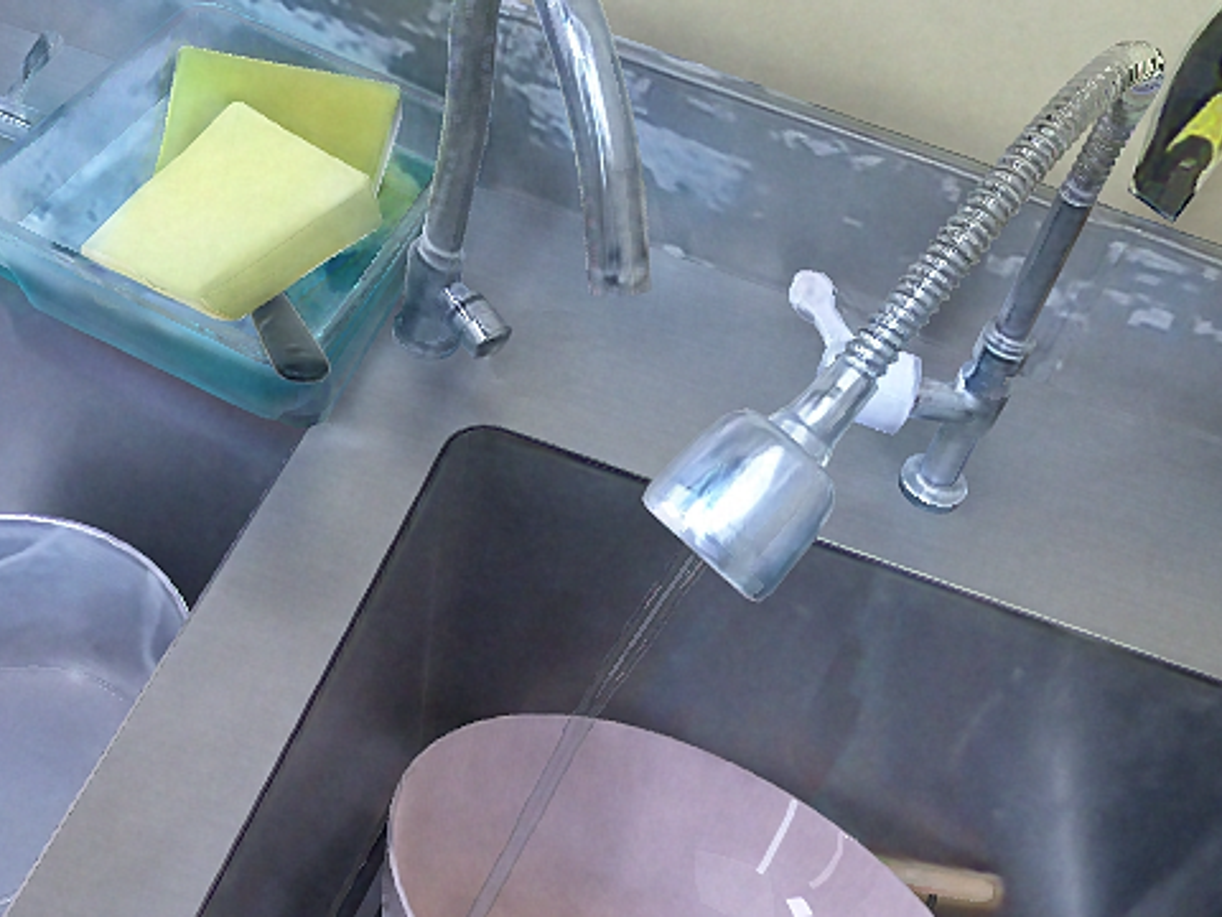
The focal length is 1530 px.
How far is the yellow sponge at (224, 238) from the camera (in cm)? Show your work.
Physical size ≈ 9.9 cm
Edges: (164, 295), (321, 150)
Size in the image = √((321 - 164)² + (295 - 150)²) = 214 px
Depth = focal length · physical size / size in the image = 1530 · 9.9 / 214 = 70.8 cm
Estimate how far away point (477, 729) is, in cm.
77.5
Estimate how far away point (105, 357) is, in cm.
76.1
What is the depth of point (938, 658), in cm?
76.0
